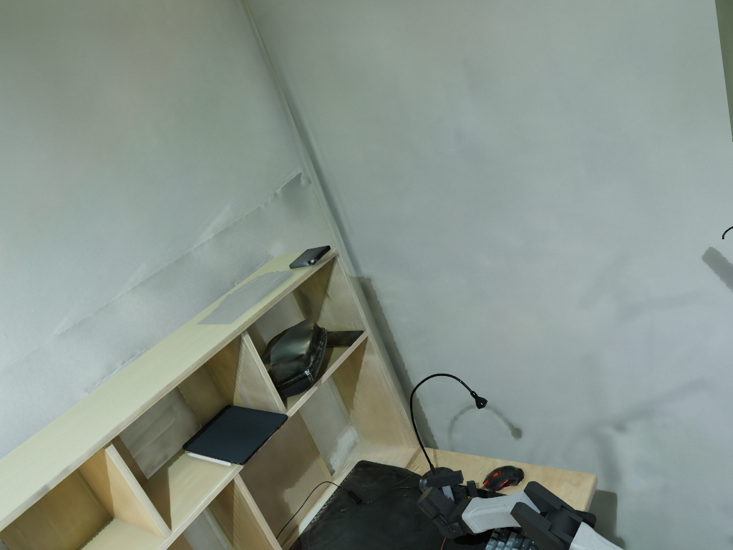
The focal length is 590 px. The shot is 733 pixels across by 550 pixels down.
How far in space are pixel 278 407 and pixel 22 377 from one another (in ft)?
1.927

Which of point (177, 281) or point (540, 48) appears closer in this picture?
point (540, 48)

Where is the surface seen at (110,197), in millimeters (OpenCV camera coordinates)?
(-648, -197, 1488)

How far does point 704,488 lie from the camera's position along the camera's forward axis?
1859 mm

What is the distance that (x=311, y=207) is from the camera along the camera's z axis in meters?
2.055

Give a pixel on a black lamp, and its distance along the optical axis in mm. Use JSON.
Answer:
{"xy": [424, 483], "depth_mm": 1789}

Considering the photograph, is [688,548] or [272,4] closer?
[272,4]

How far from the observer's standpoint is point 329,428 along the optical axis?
6.777 ft

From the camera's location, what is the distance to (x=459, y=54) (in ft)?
5.213

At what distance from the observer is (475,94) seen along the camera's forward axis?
1621mm

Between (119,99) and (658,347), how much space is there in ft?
5.371

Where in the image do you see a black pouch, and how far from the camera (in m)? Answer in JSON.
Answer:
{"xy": [296, 369], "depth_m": 1.529}

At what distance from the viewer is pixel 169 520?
1298mm

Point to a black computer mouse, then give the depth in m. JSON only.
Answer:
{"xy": [511, 472], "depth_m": 1.690}

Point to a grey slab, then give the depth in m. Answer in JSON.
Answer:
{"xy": [229, 311], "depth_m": 1.532}

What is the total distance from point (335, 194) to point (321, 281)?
424mm

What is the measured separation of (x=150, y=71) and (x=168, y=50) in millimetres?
95

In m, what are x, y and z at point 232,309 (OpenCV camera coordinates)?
(-0.353, 0.089, 1.546)

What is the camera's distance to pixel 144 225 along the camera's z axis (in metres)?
1.555

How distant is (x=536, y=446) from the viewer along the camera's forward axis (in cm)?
216.4

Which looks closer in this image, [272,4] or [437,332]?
[272,4]
